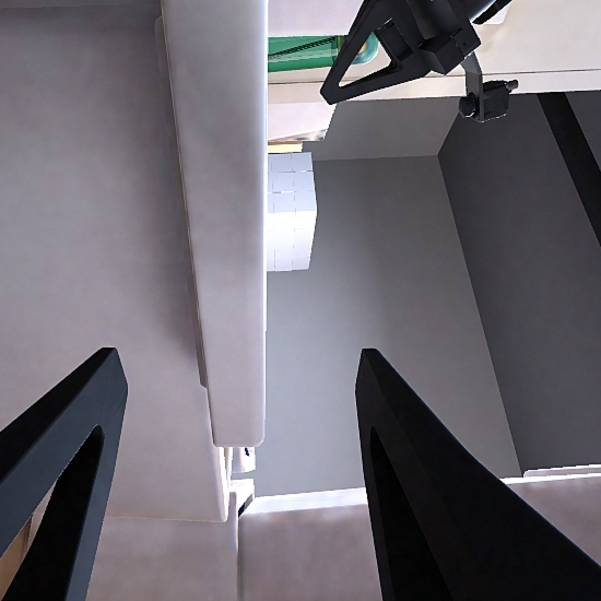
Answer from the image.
deeper of the white foam lid near (221, 14) and the point at (95, 167): The point at (95, 167).
camera-nearest of the point at (84, 365) and the point at (160, 325): The point at (84, 365).
the point at (78, 562) z-depth: 7.7 cm.
camera range to the point at (61, 449): 6.8 cm.
the point at (145, 306) depth value: 15.2 cm.
the point at (242, 538) camera range: 33.7 cm.
the white foam lid near (221, 14) to the point at (160, 325) dist: 11.2 cm.
